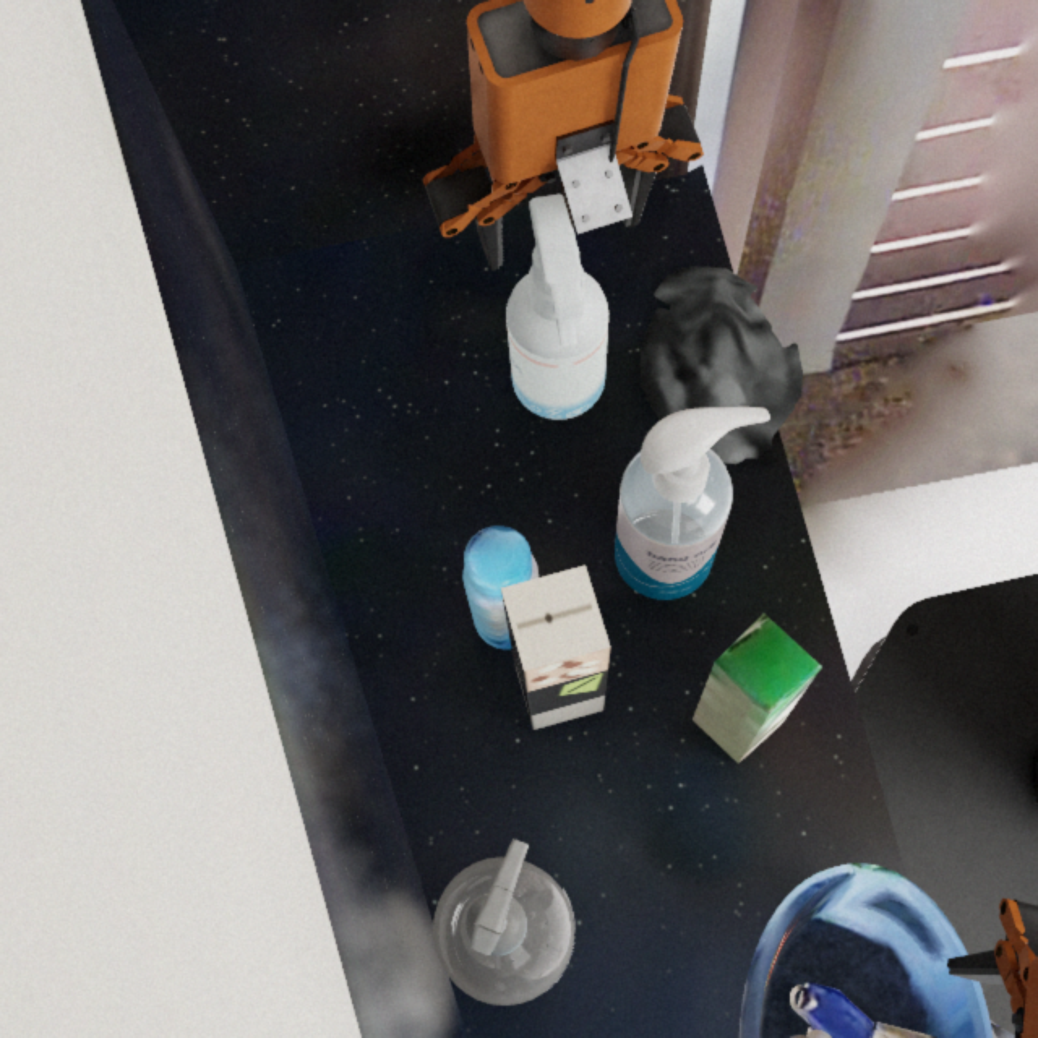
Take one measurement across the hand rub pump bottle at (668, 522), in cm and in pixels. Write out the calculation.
True span ~ 6.5 cm
Opposite edges: (617, 518), (724, 528)
Span in pixels = sqrt((724 - 617)**2 + (528 - 518)**2) = 107 px
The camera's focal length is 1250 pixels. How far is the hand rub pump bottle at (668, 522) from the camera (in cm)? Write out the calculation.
Distance = focal length * true span / span in pixels = 1250 * 6.5 / 107 = 75.9 cm
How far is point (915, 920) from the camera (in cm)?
68.5
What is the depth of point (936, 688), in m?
1.301
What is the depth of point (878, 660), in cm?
131.4
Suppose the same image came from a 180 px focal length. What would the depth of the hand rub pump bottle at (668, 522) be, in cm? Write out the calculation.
Distance = focal length * true span / span in pixels = 180 * 6.5 / 107 = 10.9 cm
